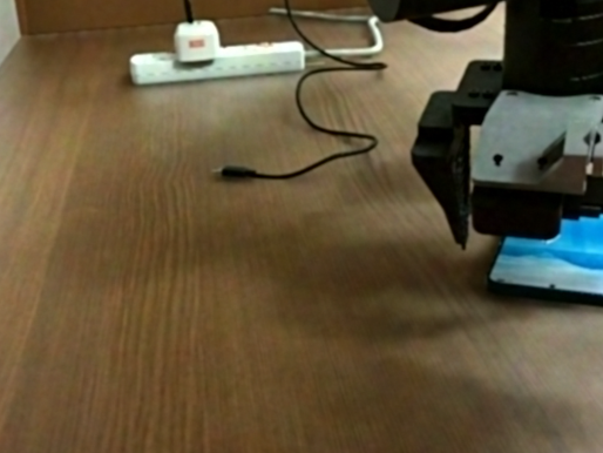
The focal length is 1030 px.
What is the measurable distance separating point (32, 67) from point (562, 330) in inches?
37.45

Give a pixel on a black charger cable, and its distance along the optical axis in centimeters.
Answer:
(366,135), 90.4 centimeters

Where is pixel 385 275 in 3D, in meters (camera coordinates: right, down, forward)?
(0.053, 0.031, 0.651)

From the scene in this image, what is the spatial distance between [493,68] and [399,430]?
0.697 feet

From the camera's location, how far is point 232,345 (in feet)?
1.88

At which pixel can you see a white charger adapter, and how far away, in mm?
(205, 48), 1172 mm

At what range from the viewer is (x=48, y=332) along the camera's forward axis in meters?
0.60

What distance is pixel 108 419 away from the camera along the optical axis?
50.6 cm

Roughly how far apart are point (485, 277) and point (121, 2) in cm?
106.1

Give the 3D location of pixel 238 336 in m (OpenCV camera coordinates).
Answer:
(-0.036, 0.063, 0.583)

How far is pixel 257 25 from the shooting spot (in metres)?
1.51

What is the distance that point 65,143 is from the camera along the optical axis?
983 mm

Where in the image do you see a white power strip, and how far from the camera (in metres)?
[273, 59], 1.200 metres

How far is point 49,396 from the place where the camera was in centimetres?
53.1

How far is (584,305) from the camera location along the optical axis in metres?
0.60

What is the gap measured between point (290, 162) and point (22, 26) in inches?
32.76

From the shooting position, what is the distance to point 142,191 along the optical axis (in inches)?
32.82
